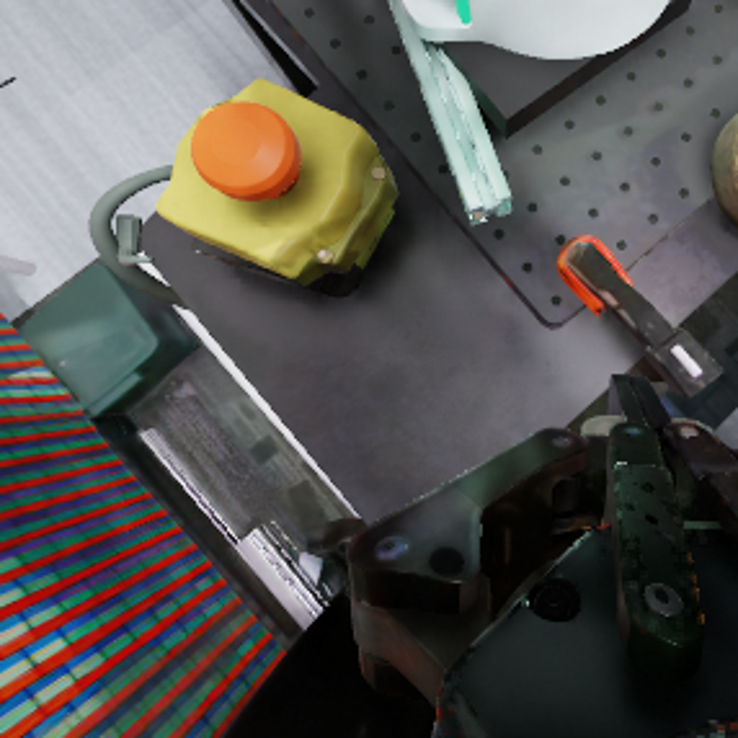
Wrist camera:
Query: farther from camera: the stop button at 300,192 than the surface at 408,153? Write 1 for yes and 0 for no.
Result: 0
Query: Which one is less deep in the scene, the surface at 362,687 or the surface at 432,357?
Result: The surface at 432,357.
Query: What's the distance to the surface at 439,336 from the camera position? [inches]
Result: 11.4 in.
Query: Judging by depth only, is the surface at 166,594 nearer to the viewer than the surface at 321,512? Write 1 for yes and 0 for no.
Result: 1
Query: distance from camera to the surface at 94,442? [inches]
Result: 44.5 in.
